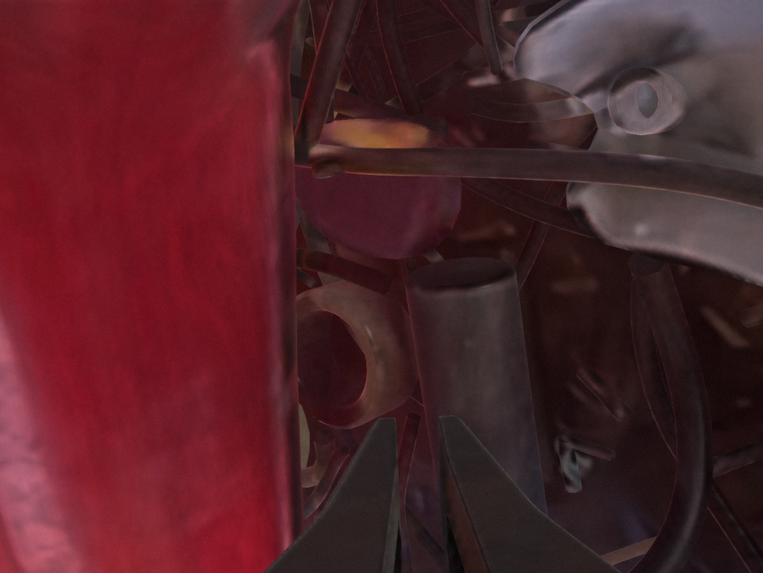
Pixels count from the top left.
To line up with the spot at pixel (276, 175), the gripper must shift left.
The gap from the gripper tips to the spot at pixel (306, 28) is around 10.4 cm.
Taken left-right from the claw, the spot at pixel (646, 266) is located 3.7 cm to the right.
Measured along the approach axis, the fingertips are short of the spot at pixel (276, 175) by 1.3 cm.
Depth-wise, along the approach, the spot at pixel (646, 266) lies in front of the fingers by 1.8 cm.
For the fingers to point right at the spot at pixel (276, 175), the wrist-cam view says move up.
